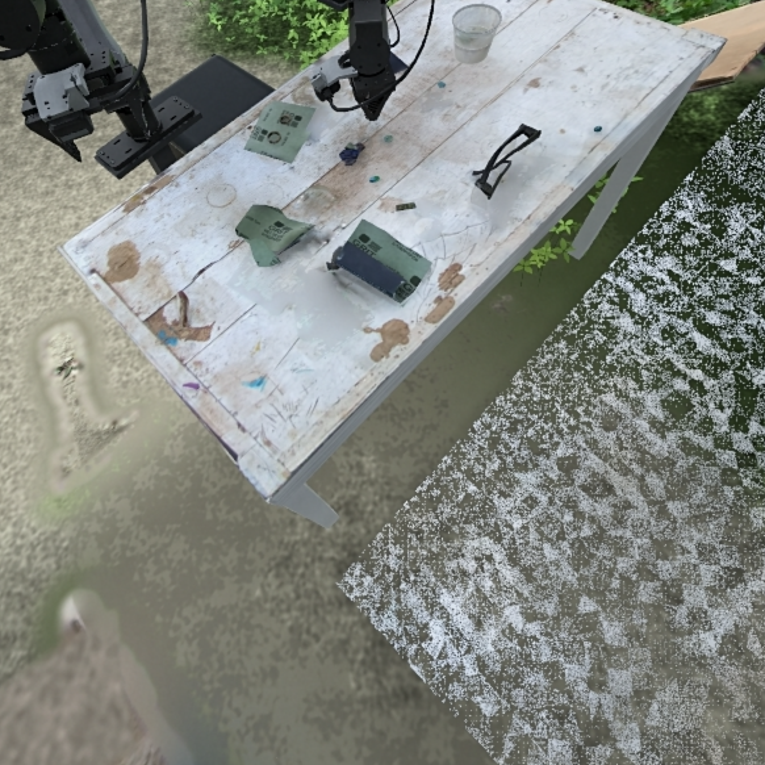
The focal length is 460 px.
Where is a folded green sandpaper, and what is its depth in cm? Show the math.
Pixel: (371, 243)
Edge pixels: (345, 243), (415, 289)
Apparent span = √((415 - 345)² + (289 - 243)²) = 84 px
Actual span ≈ 13.2 cm
Depth = focal length · actual span / apparent span = 460 · 13.2 / 84 = 72.3 cm
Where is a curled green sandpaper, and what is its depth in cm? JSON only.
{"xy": [254, 224], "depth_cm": 77.4}
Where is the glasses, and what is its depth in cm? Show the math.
Pixel: (525, 136)
Edge pixels: (471, 202), (526, 125)
Apparent span = √((526 - 471)² + (202 - 125)²) = 95 px
Actual span ≈ 15.0 cm
Depth = focal length · actual span / apparent span = 460 · 15.0 / 95 = 72.6 cm
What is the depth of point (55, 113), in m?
0.492
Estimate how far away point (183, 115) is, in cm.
90.2
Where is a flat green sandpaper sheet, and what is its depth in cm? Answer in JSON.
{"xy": [285, 149], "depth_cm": 85.0}
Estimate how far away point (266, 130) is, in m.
0.877
